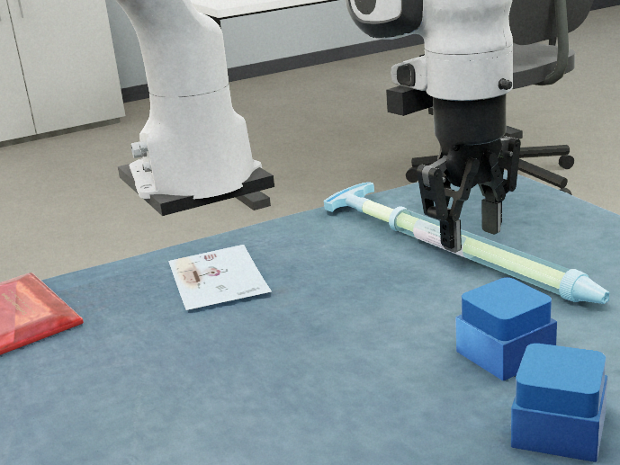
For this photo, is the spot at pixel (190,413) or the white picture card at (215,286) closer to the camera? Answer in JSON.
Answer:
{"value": "spot at pixel (190,413)"}
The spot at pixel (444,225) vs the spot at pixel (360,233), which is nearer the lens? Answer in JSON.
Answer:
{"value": "spot at pixel (444,225)"}
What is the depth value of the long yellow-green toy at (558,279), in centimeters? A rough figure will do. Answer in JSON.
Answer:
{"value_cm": 85}
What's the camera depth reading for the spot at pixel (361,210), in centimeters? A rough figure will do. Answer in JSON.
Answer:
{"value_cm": 109}
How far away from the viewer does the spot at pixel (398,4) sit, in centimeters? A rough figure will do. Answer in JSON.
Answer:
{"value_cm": 84}
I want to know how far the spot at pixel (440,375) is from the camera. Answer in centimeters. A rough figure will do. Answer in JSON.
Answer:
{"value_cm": 75}
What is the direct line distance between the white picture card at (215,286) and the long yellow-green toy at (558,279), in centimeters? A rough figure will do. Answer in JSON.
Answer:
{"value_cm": 37}
